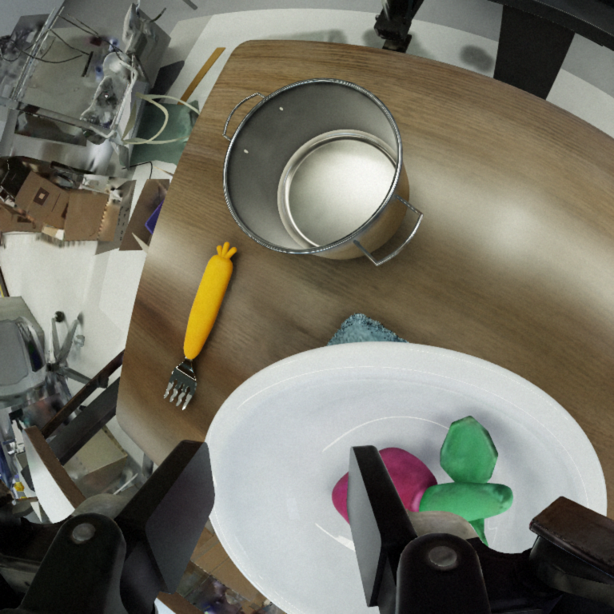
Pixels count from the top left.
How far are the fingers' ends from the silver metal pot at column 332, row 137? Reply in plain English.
Roughly 8.0 inches.
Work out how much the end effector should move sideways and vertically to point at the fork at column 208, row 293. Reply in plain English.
Correction is 2.6 inches left and 1.8 inches up.
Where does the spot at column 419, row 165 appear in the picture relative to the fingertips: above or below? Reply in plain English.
The spot at column 419, row 165 appears above the fingertips in the picture.
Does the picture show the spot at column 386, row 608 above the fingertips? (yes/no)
No.
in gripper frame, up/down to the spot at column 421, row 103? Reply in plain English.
Go 6.9 inches up.
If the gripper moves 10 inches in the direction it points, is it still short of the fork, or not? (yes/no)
no
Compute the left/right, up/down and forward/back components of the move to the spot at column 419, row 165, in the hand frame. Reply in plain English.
3.1 inches right, 5.0 inches up and 4.3 inches forward, relative to the hand.
